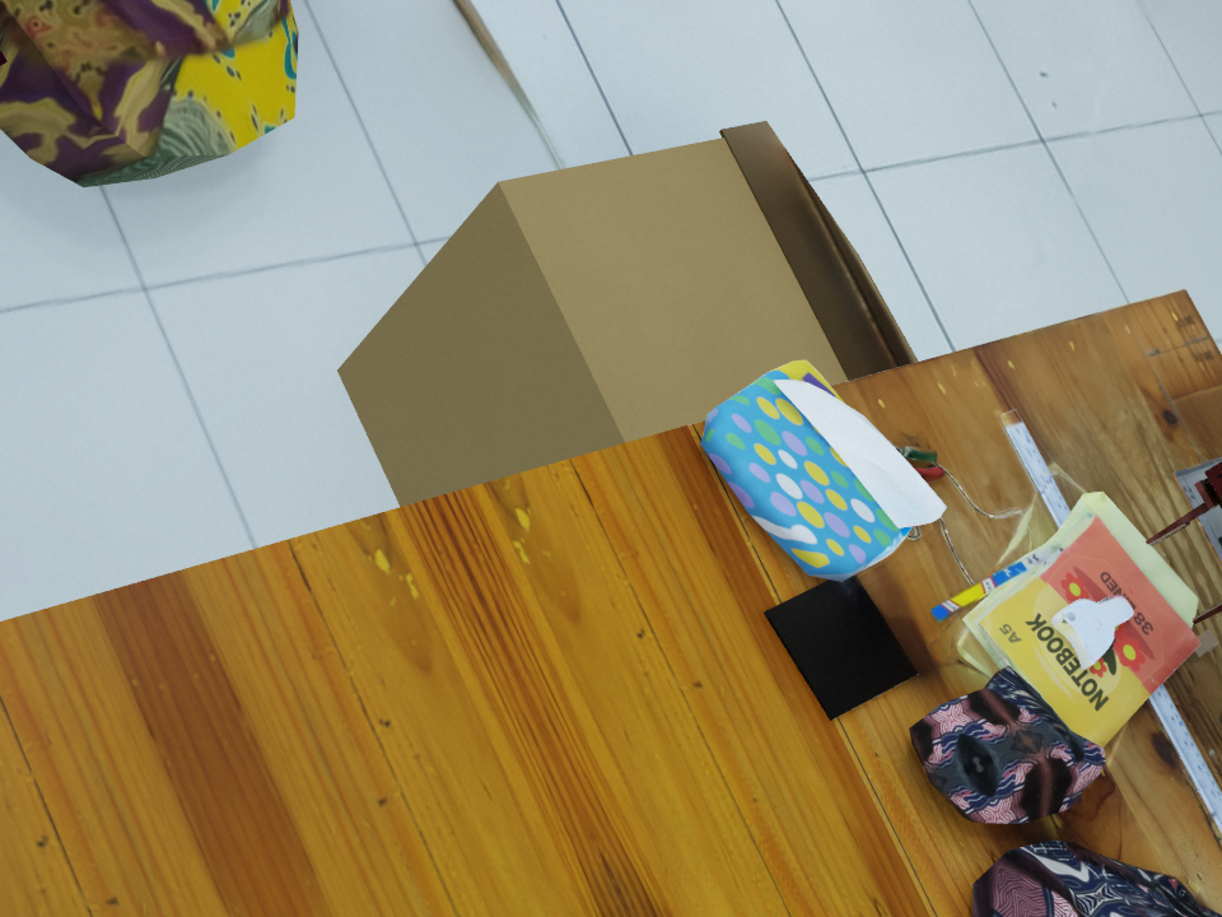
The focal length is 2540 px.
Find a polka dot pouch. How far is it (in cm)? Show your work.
Position in the image: (812, 501)
Edge pixels: (737, 392), (891, 552)
Size in the image = √((891 - 737)² + (552 - 392)²) = 222 px
Actual size ≈ 19.8 cm
Distance from the camera = focal length × actual size / size in the image = 2540 × 19.8 / 222 = 226.5 cm
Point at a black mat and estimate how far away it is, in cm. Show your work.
Position in the image: (843, 653)
Edge pixels: (807, 589), (874, 696)
Size in the image = √((874 - 807)² + (696 - 589)²) = 126 px
Actual size ≈ 11.0 cm
Distance from the camera = focal length × actual size / size in the image = 2540 × 11.0 / 126 = 221.7 cm
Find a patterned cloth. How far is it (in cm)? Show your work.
Position in the image: (1029, 773)
Edge pixels: (951, 700), (1061, 811)
Size in the image = √((1061 - 951)² + (811 - 700)²) = 156 px
Actual size ≈ 13.6 cm
Distance from the camera = focal length × actual size / size in the image = 2540 × 13.6 / 156 = 221.4 cm
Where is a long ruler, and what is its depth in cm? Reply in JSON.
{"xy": [1194, 767], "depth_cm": 237.1}
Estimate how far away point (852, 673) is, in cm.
221.1
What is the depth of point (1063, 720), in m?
2.31
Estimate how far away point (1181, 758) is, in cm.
236.9
